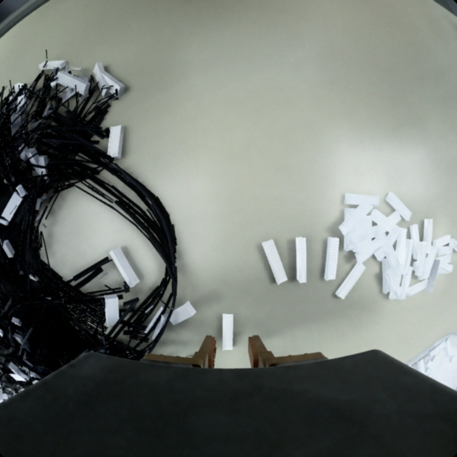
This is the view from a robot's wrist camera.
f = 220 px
What left/right and up/down correction puts point <221, 312> dead ahead of the jaws? Roughly is fine.
left: 0 inches and up: 1 inch
Does the end effector need a leftward or rightward shift to align with point <456, 298>?
right
What's the distance to the white connector at <227, 330> from the camera position? Roughly is fine.
6 inches
Which way is point <191, 338>, left or right of the gripper jaws?
left
